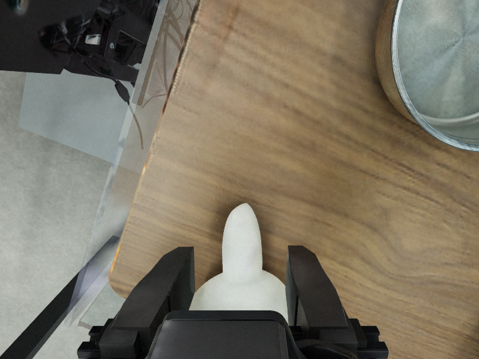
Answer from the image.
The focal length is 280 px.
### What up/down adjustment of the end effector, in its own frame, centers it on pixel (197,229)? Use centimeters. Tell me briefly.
0.4 cm up relative to the gripper axis.

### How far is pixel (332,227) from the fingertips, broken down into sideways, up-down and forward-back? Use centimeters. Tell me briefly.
Looks like 5.5 cm right, 0.5 cm up and 3.7 cm forward.

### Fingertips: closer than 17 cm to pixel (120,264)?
yes

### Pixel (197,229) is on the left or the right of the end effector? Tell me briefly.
Left, as far as I can tell.

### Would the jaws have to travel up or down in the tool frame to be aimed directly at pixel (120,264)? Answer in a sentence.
In the end effector's frame, pointing straight at pixel (120,264) requires the gripper to move down.

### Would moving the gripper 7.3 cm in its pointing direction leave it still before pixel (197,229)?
no

